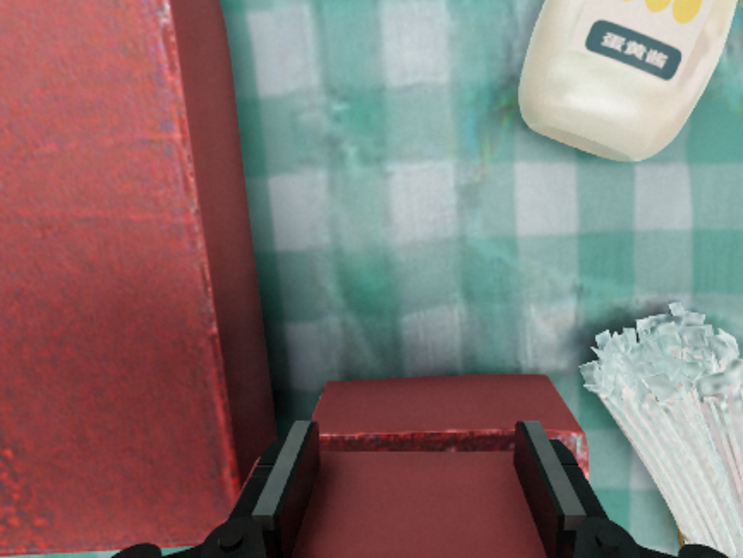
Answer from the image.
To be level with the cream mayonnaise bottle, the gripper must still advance 0.032 m.
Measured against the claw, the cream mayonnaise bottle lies right.
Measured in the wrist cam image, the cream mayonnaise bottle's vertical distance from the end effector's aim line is 0.133 m up.
